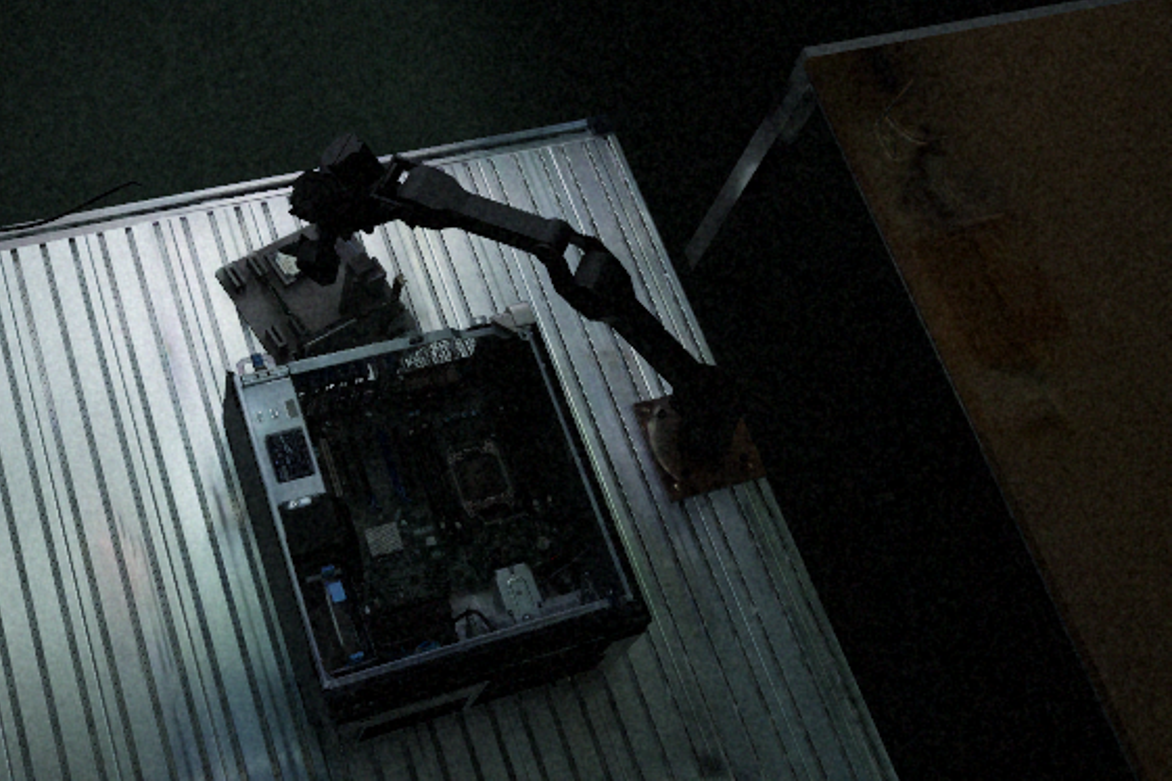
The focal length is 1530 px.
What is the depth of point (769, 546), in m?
2.16
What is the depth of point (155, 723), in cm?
187.7
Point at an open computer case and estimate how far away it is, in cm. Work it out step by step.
Pixel: (485, 541)
Opposite edges: (378, 342), (489, 701)
Size in pixels = √((489 - 378)² + (701 - 342)²) = 376 px
Physical size ≈ 47.2 cm
Depth = focal length × physical size / size in pixels = 1530 × 47.2 / 376 = 192.1 cm
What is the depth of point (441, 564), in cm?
202.0
